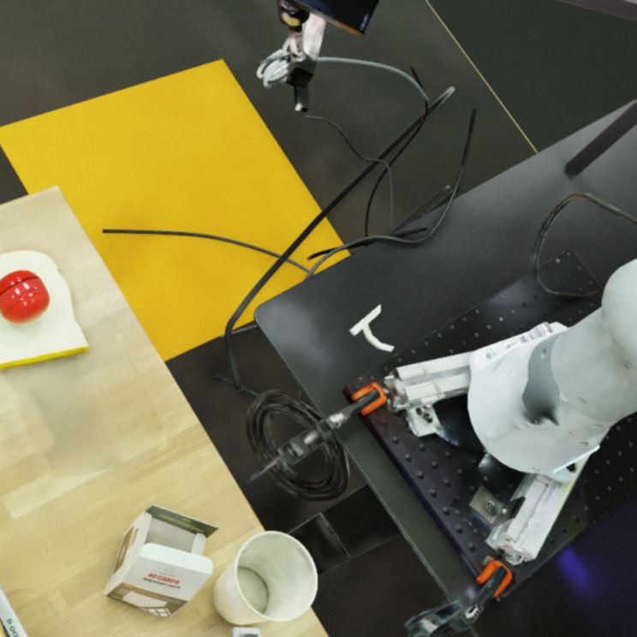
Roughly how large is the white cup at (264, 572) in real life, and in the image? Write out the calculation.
Real size: about 8.6 cm
Opposite edges: (261, 532), (268, 620)
Size in the image = sqrt((268 - 261)^2 + (620 - 532)^2) = 88 px
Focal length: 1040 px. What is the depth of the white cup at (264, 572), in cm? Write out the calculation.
Depth = focal length * real size / size in the image = 1040 * 8.6 / 88 = 101.6 cm
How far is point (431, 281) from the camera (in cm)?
138.7
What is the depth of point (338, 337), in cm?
130.1
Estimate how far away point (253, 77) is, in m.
2.413
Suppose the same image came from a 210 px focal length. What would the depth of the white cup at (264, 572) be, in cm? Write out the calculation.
Depth = focal length * real size / size in the image = 210 * 8.6 / 88 = 20.5 cm
